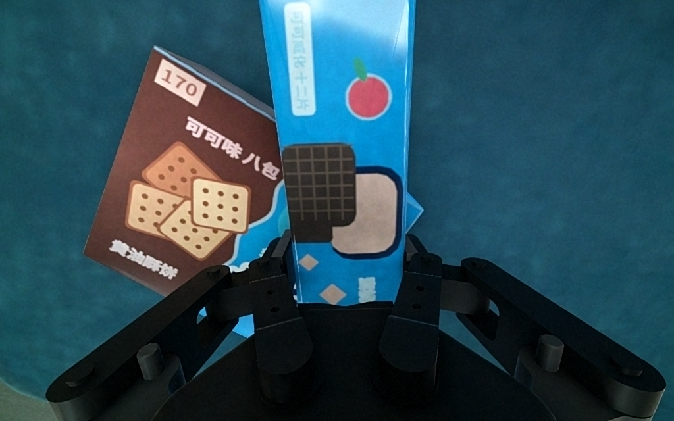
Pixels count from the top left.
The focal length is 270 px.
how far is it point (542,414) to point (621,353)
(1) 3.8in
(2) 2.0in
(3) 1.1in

3

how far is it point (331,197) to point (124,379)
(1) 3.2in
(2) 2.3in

1

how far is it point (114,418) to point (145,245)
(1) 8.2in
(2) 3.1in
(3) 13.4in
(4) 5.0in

4

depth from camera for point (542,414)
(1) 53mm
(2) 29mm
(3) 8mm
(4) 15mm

1

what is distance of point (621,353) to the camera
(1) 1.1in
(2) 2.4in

2

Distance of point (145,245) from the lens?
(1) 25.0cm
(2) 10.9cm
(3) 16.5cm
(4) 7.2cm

3

